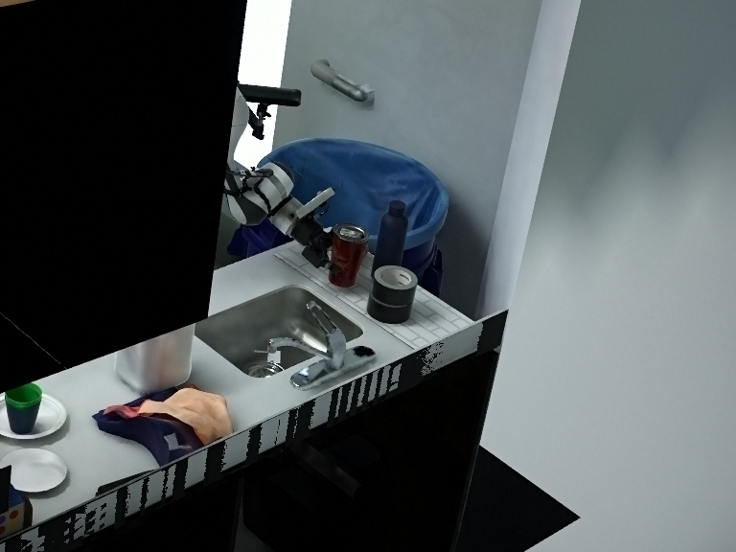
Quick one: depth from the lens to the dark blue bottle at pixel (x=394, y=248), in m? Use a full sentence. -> Judging by eye, the dark blue bottle at pixel (x=394, y=248) is 4.53 meters from the camera.
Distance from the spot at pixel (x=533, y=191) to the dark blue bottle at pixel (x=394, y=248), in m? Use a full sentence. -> In the real scene, the dark blue bottle at pixel (x=394, y=248) and the spot at pixel (x=533, y=191) are separated by 0.42 meters, point to point.
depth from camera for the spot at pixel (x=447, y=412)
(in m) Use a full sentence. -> The spot at pixel (x=447, y=412) lies at roughly 4.63 meters from the camera.
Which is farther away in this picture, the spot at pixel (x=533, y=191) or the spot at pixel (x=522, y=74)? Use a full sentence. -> Given the spot at pixel (x=533, y=191) and the spot at pixel (x=522, y=74), the farther one from the lens is the spot at pixel (x=522, y=74).
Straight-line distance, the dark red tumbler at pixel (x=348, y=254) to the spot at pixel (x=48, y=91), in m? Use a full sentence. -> The spot at pixel (x=48, y=91) lies at a distance from the dark red tumbler at pixel (x=348, y=254) of about 1.58 meters.
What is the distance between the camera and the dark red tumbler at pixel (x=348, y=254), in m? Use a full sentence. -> Judging by eye, the dark red tumbler at pixel (x=348, y=254) is 4.44 meters from the camera.
